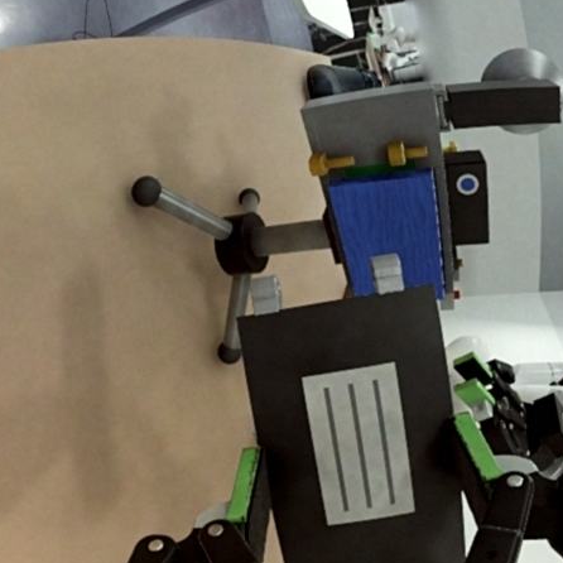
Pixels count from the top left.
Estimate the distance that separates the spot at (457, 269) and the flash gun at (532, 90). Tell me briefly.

Approximately 129 millimeters.

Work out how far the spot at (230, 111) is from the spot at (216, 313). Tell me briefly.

About 201 millimeters apart.

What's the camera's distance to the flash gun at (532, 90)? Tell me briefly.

It's about 172 millimeters away.

